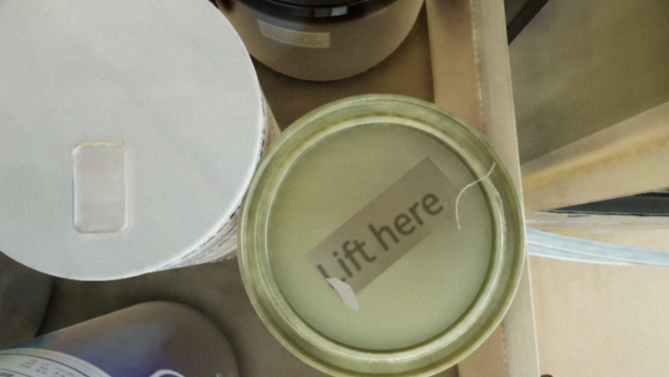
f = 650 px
The round container at column 356, row 192 — depth, in centimeters?
17.8 cm.
Is the spot at column 442, row 258 farther from the camera than the spot at column 302, row 73? (Y/N)
N.
From the camera, how far is the spot at column 645, row 187, in centimeters?
29.1 cm.
